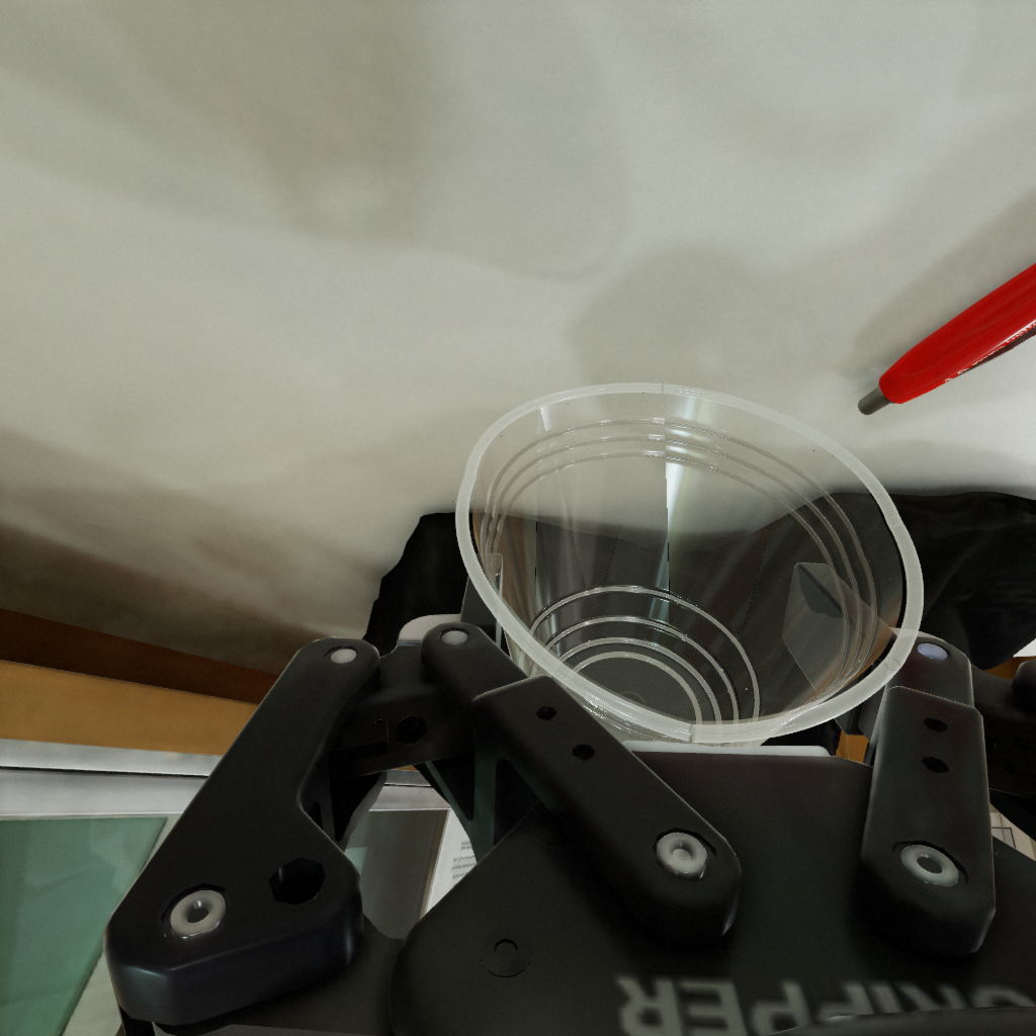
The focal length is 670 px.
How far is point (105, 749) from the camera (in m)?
0.270
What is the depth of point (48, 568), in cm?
37.7
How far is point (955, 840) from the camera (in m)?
0.072
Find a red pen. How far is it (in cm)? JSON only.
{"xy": [1000, 322], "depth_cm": 15.8}
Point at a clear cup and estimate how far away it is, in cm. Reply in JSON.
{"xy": [711, 533], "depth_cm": 17.9}
